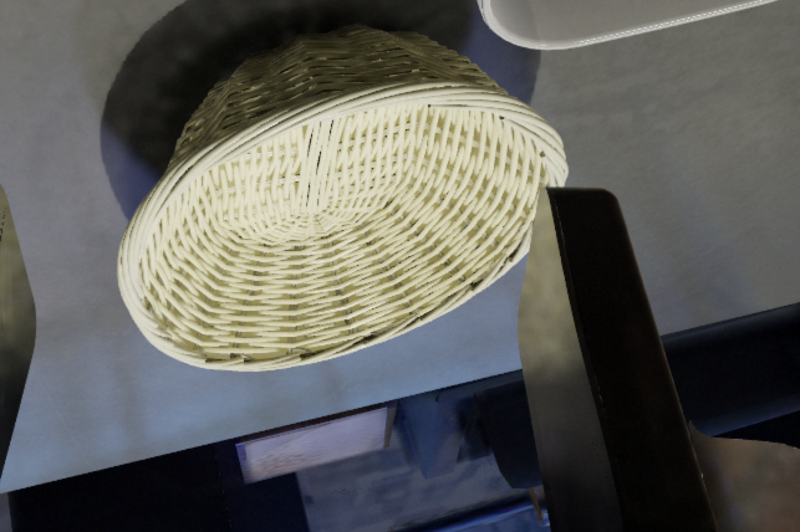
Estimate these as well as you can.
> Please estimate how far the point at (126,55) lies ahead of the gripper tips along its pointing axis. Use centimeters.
20.8
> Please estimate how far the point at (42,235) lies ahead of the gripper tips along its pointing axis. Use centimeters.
23.7
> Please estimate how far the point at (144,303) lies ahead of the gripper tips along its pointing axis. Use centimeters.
19.6
